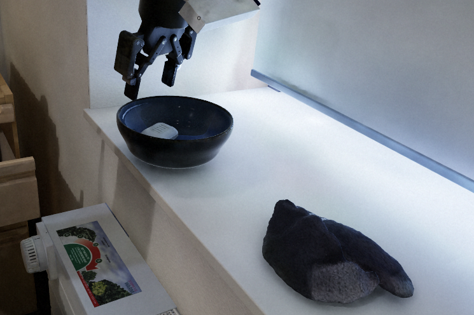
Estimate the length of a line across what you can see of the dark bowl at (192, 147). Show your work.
Physical span ≈ 16.6 cm
Edges: (119, 132), (232, 132)
Apparent span = 232 - 119 = 113 px
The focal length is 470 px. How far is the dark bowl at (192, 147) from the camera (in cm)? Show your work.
Depth = focal length × physical span / apparent span = 470 × 16.6 / 113 = 69.0 cm
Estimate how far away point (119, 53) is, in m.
0.631
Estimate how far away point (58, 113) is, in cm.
113.9
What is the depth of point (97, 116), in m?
0.878
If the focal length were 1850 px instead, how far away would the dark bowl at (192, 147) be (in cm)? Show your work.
Depth = focal length × physical span / apparent span = 1850 × 16.6 / 113 = 271.8 cm
